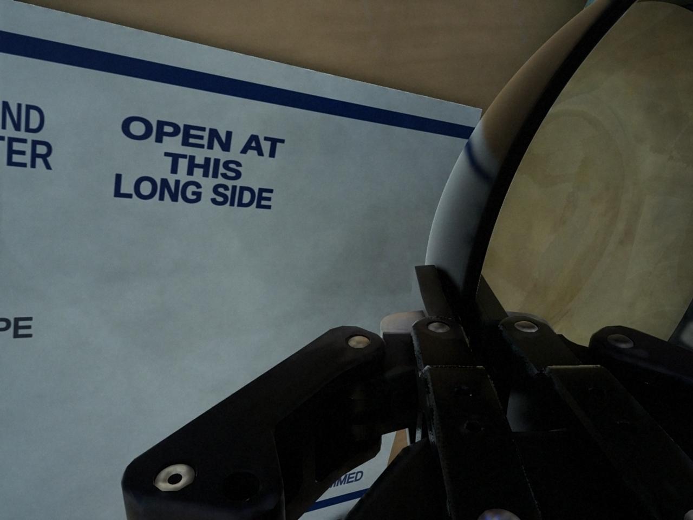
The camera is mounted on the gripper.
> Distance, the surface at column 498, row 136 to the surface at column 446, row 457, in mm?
89 millimetres
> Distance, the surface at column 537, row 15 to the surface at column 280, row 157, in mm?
153 millimetres
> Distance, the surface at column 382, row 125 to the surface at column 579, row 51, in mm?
119 millimetres
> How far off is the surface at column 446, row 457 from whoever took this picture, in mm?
77 millimetres
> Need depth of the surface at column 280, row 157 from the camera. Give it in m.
0.222 metres
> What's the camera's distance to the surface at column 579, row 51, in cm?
12.8 centimetres
